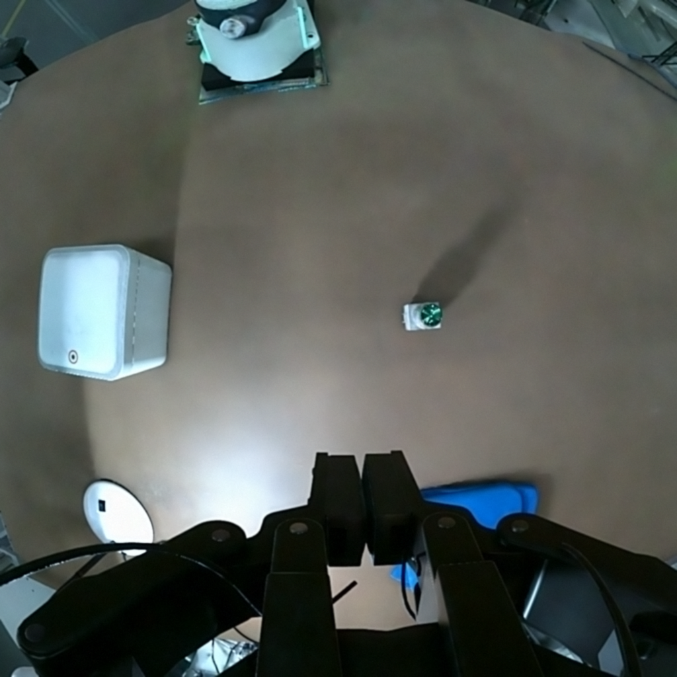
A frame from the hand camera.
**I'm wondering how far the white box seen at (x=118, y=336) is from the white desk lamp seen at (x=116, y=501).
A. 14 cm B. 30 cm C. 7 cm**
B. 30 cm

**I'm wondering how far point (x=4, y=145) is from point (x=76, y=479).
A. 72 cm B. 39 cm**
A. 72 cm

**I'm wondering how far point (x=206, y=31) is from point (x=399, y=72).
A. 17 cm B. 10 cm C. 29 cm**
C. 29 cm

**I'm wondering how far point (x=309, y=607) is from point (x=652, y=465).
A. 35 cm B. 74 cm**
B. 74 cm

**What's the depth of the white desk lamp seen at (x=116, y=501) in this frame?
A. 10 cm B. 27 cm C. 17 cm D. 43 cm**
D. 43 cm

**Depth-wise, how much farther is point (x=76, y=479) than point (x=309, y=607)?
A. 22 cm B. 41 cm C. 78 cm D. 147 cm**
B. 41 cm

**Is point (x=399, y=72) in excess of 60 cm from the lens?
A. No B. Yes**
A. No

